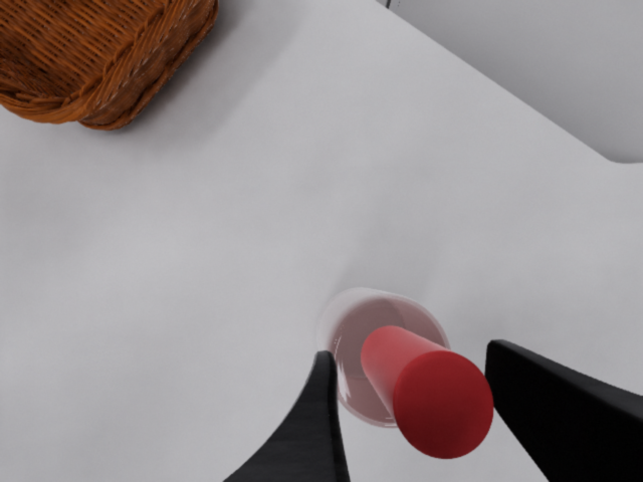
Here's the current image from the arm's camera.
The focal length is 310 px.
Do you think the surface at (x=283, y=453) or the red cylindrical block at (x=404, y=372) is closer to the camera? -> surface at (x=283, y=453)
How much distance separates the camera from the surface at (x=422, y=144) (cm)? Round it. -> 26
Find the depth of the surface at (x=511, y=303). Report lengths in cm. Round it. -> 24
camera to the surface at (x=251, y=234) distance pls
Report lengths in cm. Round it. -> 24
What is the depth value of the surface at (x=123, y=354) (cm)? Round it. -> 23
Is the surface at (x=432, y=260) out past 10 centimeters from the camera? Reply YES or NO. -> YES
